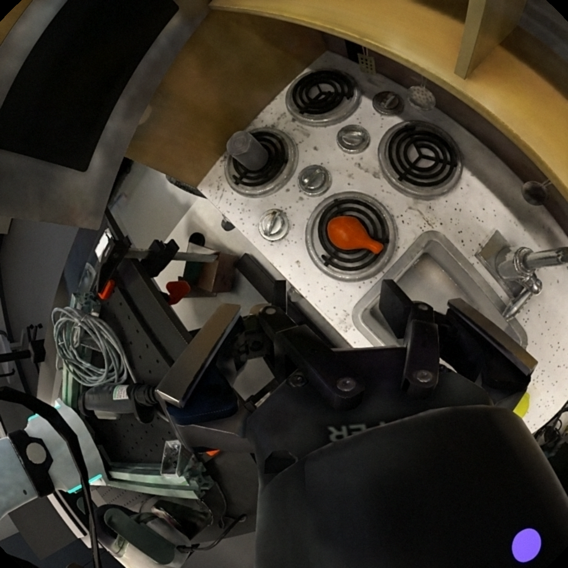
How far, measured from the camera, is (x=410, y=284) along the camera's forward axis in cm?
40.7

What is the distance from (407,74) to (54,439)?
80.7 centimetres

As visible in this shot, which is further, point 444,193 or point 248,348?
point 444,193

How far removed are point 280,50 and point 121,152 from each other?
321mm

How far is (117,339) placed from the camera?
0.312 metres

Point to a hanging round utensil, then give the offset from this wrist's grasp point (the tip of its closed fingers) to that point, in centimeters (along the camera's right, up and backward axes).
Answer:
(540, 193), offset (28.6, 11.4, -3.7)

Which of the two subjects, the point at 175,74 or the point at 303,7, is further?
the point at 175,74

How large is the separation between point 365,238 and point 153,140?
13.16 inches

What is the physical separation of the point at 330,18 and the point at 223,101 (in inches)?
10.46

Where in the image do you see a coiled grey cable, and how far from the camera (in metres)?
(71,315), 0.280 metres

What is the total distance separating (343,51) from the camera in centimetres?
35.3

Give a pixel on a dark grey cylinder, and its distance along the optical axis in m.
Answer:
(243, 147), 0.345 m

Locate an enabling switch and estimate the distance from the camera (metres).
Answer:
(124,400), 0.285 metres

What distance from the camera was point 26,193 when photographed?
14.1 cm

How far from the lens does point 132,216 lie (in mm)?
1304

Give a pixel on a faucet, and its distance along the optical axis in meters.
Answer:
(556, 259), 0.159 meters

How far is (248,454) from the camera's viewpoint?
27.4cm

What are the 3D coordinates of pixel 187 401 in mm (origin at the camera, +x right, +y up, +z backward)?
(-30, -37, -74)

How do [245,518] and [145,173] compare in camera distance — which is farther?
[145,173]

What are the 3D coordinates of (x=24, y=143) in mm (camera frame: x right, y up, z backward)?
(-209, 113, -119)

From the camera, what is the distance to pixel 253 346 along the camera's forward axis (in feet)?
0.405

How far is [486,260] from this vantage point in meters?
0.292
